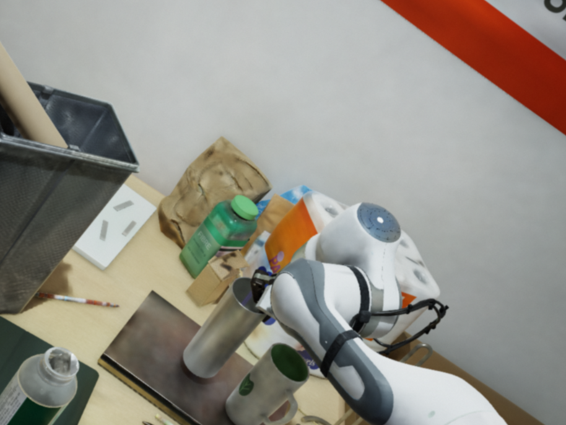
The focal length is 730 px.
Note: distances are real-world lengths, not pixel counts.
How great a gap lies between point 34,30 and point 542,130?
114.5cm

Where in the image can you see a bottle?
(21, 417)

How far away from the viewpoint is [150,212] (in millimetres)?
1648

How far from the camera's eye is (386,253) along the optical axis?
3.189ft

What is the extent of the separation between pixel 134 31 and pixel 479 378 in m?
1.246

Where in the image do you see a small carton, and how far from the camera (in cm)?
[223,268], 148.4 cm

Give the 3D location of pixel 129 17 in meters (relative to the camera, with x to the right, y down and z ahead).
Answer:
(-0.332, -0.423, 1.576)

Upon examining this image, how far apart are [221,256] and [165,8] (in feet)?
1.792

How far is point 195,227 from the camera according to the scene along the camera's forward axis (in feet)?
5.385

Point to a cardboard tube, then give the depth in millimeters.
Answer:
(7,71), 972 millimeters

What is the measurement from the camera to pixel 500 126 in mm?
1620

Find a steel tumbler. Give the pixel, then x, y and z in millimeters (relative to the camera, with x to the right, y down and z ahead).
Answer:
(225,331), at (-96, 200, 1229)

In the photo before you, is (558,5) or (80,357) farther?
(558,5)

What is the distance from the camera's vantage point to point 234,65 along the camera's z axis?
1.606m

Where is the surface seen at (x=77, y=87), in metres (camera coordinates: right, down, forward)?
(-0.469, -0.284, 1.662)

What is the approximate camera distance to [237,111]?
1656 mm

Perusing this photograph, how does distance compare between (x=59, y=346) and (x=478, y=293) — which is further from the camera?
(x=478, y=293)

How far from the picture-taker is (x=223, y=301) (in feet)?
4.025

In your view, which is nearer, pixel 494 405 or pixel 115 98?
pixel 115 98

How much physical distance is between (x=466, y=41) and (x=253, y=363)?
2.651ft

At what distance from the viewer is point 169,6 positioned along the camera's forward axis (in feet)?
5.112
